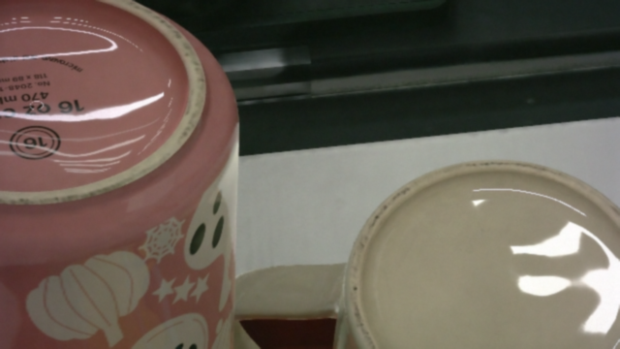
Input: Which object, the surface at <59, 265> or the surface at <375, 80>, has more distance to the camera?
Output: The surface at <375, 80>
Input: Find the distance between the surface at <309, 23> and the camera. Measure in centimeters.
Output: 65.5 cm
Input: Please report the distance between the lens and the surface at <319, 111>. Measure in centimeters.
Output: 66.9 cm
